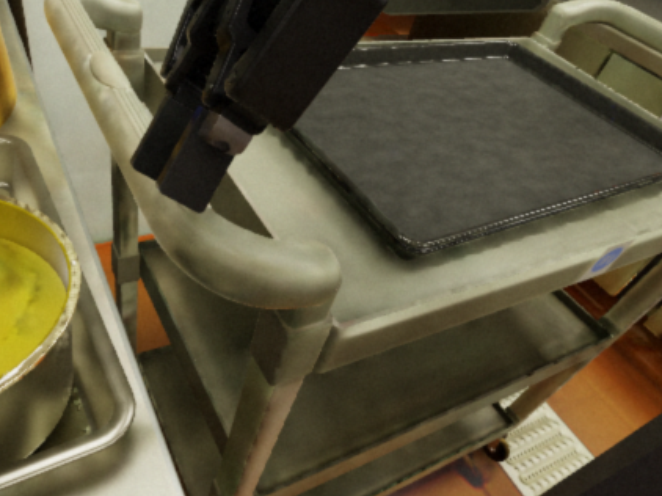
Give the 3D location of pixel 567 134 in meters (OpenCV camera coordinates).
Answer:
(0.344, -0.166, 0.836)

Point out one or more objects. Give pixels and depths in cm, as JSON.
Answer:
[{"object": "dark baking tray", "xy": [460, 143], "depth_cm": 72.3}]

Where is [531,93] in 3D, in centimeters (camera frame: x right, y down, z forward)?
(32.2, -25.3, 92.5)

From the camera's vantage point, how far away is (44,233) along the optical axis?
350 mm

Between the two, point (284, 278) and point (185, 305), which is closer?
point (284, 278)

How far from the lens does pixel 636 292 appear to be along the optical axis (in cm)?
103.7

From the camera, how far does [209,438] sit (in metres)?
1.05

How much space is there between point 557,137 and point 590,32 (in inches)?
43.91

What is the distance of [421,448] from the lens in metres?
1.19

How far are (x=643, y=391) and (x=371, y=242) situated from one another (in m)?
1.65

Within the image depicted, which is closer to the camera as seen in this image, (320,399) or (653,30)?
(320,399)

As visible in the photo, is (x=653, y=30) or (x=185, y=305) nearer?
(x=185, y=305)

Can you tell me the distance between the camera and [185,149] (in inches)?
7.83

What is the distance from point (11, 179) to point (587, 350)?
1.01 metres

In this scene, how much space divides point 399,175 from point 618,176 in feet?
1.13

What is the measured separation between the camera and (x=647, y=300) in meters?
1.02

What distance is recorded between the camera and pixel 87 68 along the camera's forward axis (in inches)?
16.43

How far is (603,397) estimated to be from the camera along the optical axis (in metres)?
1.71
